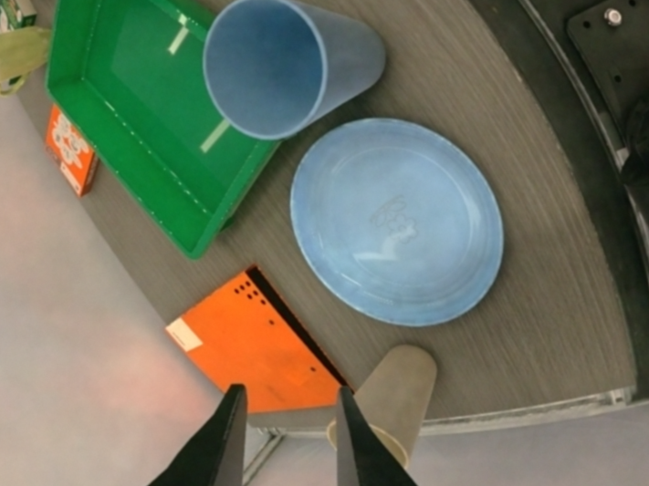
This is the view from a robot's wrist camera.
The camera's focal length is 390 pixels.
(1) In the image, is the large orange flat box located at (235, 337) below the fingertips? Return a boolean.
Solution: False.
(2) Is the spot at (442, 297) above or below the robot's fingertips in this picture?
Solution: The spot at (442, 297) appears above the robot's fingertips in the picture.
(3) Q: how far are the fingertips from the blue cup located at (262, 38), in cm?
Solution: 23.5 cm, roughly.
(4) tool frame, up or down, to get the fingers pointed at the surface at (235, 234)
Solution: You'd move up.
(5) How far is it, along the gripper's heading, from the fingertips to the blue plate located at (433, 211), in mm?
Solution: Around 179 mm forward.
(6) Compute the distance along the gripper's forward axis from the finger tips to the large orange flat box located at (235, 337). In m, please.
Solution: 0.381 m more.
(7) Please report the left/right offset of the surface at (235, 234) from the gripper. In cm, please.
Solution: 7.3 cm left or so.
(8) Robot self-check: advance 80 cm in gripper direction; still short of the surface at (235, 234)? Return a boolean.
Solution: False
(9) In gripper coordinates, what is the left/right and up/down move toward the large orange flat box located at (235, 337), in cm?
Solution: It's 8.9 cm left and 14.7 cm down.
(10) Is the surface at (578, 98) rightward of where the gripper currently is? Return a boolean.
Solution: True
